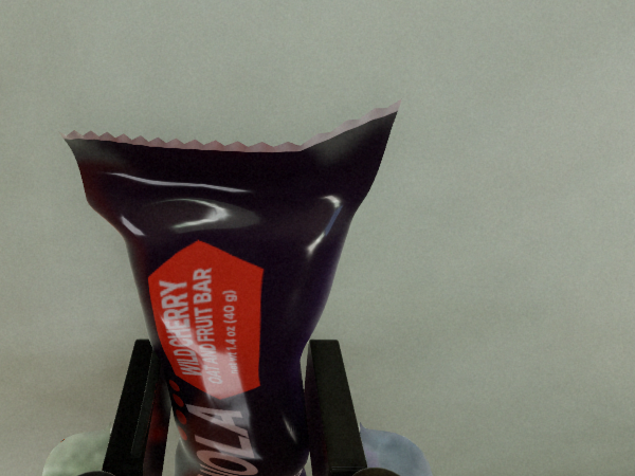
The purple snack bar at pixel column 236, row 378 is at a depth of 104 mm.
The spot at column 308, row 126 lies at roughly 149 mm from the camera.
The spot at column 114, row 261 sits 174 mm from the camera.
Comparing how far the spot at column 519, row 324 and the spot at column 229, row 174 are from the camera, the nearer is the spot at column 229, row 174.
